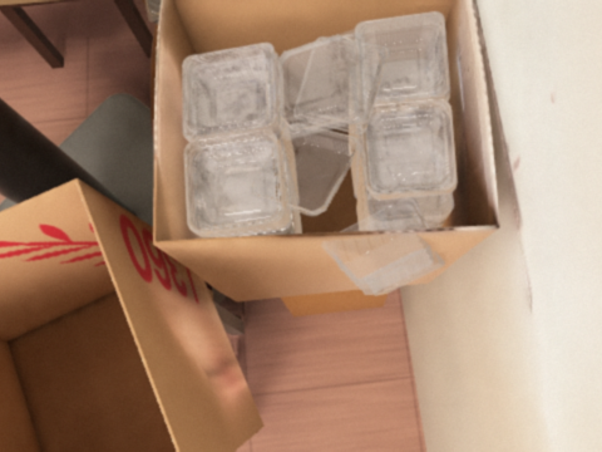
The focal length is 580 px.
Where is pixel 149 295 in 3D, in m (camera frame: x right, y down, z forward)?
(-0.151, 0.070, 0.588)

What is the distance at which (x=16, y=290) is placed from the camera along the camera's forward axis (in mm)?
729

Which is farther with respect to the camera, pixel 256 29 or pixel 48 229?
pixel 256 29

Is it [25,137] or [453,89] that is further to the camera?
[25,137]

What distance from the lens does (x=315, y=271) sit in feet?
2.339

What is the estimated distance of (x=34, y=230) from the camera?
596 millimetres

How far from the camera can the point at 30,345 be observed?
2.957 ft

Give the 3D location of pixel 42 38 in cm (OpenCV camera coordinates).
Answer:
(-78.0, -56.7, 179.3)

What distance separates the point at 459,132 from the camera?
0.651 metres

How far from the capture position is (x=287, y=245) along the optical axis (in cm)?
56.1

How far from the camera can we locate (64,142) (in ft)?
5.115

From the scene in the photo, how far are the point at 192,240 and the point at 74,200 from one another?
13.1 cm

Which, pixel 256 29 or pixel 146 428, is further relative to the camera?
pixel 146 428

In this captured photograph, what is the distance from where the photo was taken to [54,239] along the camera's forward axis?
25.07 inches

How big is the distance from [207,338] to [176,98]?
11.98 inches

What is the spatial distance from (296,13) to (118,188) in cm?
96.9

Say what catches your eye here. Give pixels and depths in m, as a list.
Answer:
- clear container (307,106): 0.574 m

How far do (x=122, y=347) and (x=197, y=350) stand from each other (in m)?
0.270
